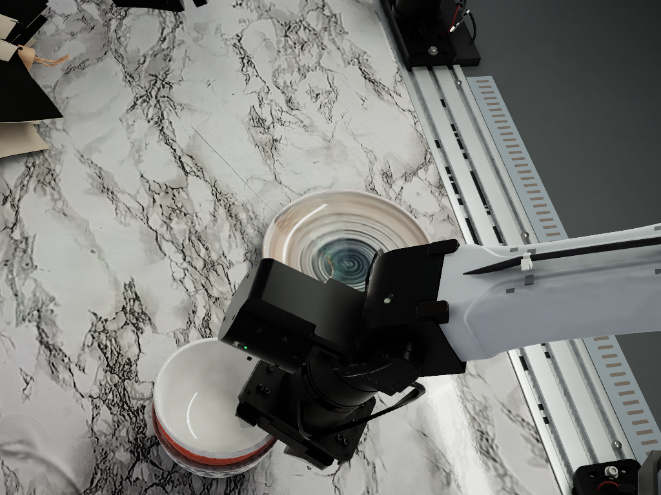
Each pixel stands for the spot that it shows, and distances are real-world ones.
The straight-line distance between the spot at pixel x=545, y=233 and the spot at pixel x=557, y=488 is 33.0 cm.
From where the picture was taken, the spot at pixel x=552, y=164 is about 114.3 cm away.
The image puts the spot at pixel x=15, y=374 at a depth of 85.4 cm.
